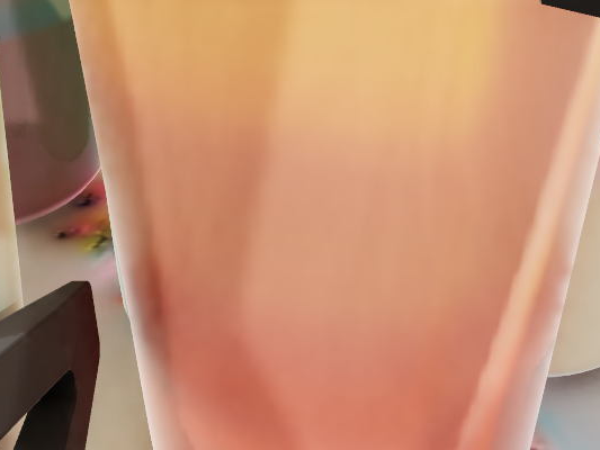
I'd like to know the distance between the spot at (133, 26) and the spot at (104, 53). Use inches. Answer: 0.4
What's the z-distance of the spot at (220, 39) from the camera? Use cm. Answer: 8.8
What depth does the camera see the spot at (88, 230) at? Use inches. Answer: 9.9
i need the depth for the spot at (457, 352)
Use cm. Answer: 11.0
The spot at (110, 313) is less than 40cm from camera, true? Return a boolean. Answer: true
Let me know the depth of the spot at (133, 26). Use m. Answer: 0.092
